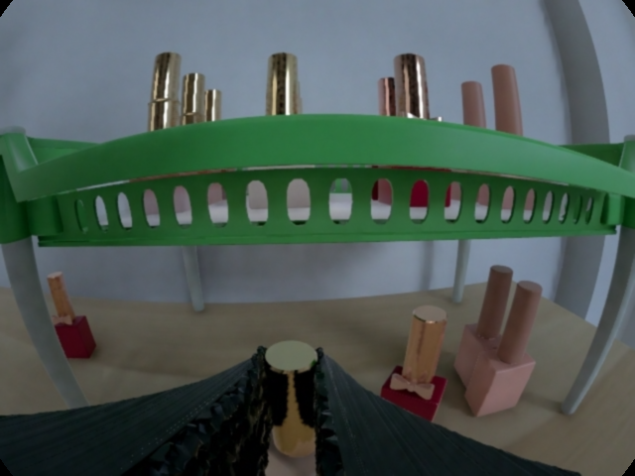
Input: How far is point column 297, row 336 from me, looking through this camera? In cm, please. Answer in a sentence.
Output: Seen from the camera, point column 297, row 336 lies at a depth of 22.2 centimetres.
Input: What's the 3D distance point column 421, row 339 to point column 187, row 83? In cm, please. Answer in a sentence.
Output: Point column 421, row 339 and point column 187, row 83 sit about 18.8 centimetres from each other.
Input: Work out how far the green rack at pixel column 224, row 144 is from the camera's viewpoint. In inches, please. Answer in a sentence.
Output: Relative to the camera, the green rack at pixel column 224, row 144 sits at a depth of 1.8 inches.
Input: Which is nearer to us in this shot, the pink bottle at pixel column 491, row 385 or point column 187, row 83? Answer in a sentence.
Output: Between point column 187, row 83 and the pink bottle at pixel column 491, row 385, the nearer to the camera turns out to be the pink bottle at pixel column 491, row 385.
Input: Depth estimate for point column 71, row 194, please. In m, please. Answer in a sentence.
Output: Point column 71, row 194 has a depth from the camera of 0.064 metres.
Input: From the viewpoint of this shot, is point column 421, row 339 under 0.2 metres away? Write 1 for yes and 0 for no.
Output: 1
